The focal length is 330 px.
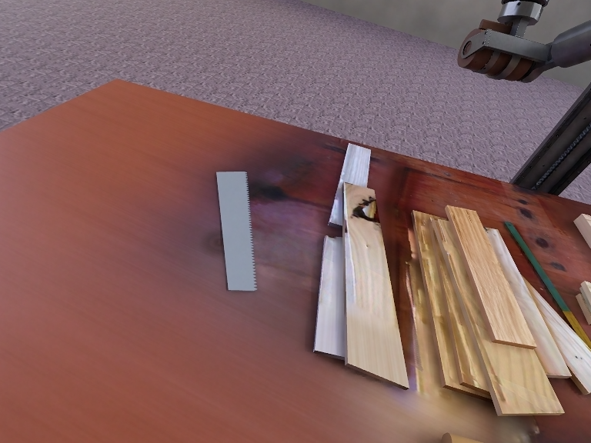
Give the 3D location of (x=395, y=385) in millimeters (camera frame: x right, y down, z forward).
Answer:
(93, 153, 303)

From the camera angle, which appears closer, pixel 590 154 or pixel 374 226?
pixel 374 226

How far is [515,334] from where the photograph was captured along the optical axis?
0.336 metres

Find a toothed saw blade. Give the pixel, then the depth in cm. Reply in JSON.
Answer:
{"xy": [238, 225], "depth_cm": 40.9}

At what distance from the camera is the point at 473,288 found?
0.377 metres

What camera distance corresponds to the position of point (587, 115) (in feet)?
3.175

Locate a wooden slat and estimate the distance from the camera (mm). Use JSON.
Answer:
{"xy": [518, 384], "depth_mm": 306}

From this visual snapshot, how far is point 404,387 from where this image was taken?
301 mm

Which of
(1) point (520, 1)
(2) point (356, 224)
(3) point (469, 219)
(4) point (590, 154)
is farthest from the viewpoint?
(4) point (590, 154)

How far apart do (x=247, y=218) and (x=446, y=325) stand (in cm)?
26.3

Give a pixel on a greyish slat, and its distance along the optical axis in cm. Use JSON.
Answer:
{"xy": [330, 301], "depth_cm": 34.9}

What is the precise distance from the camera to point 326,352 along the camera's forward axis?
30.9 cm

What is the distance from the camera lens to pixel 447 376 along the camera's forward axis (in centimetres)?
31.4

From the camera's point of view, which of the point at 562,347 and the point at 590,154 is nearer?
the point at 562,347

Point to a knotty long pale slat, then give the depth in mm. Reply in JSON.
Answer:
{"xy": [365, 237], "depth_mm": 418}

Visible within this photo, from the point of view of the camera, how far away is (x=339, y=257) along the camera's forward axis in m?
0.395

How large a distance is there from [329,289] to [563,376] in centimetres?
24.9

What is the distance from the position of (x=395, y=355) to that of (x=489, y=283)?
6.03 inches

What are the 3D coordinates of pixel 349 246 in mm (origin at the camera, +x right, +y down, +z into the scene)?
(66, 31, 399)

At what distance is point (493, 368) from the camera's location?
313 mm

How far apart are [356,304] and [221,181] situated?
252 millimetres
